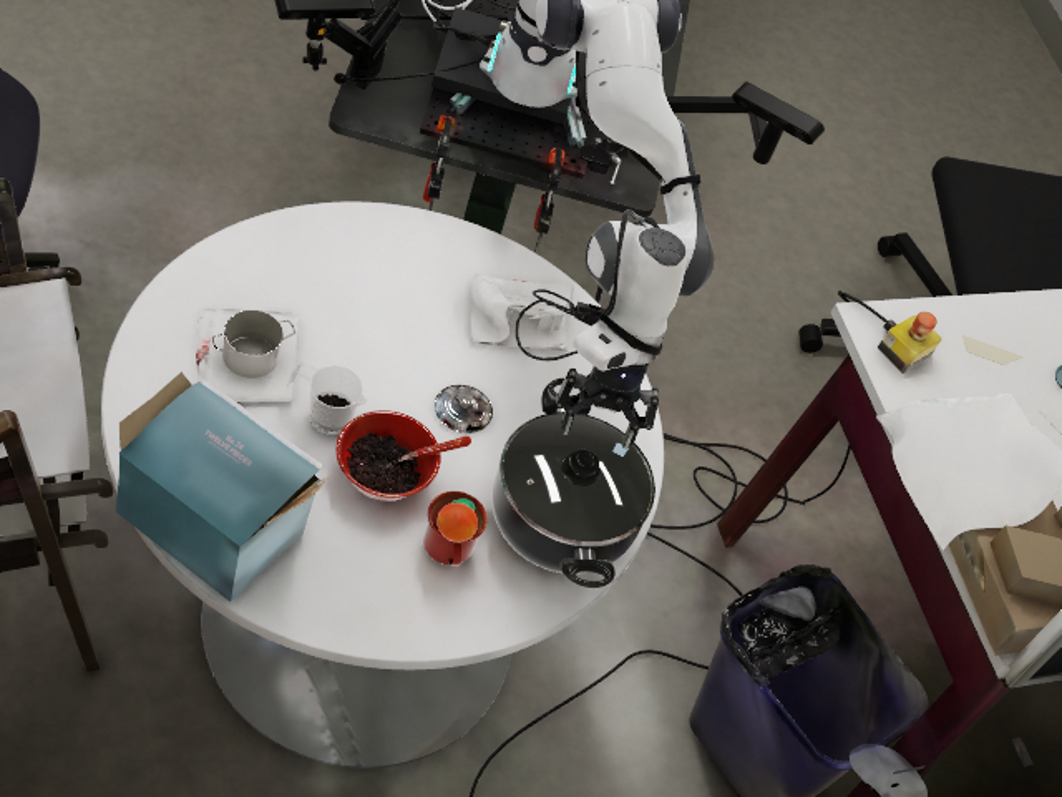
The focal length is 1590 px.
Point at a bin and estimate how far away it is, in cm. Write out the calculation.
Location: (797, 640)
Endpoints: (703, 680), (918, 680)
Span in the image = 918 - 703 = 215 px
True span ≈ 40.0 cm
Depth = focal length · true span / span in the image = 1590 · 40.0 / 215 = 295.8 cm
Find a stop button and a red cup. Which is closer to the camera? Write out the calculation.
Stop button: at (901, 342), depth ≈ 284.8 cm
Red cup: at (437, 547), depth ≈ 238.6 cm
Comparison: 238.6 < 284.8
Answer: red cup
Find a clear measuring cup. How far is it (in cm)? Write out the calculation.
Location: (322, 381)
Endpoints: (310, 406), (348, 368)
Span in the image = √((348 - 310)² + (406 - 368)²) = 54 px
True span ≈ 8.6 cm
Depth = focal length · true span / span in the image = 1590 · 8.6 / 54 = 253.2 cm
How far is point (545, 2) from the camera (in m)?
2.354
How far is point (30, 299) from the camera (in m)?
2.727
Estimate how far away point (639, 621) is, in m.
3.321
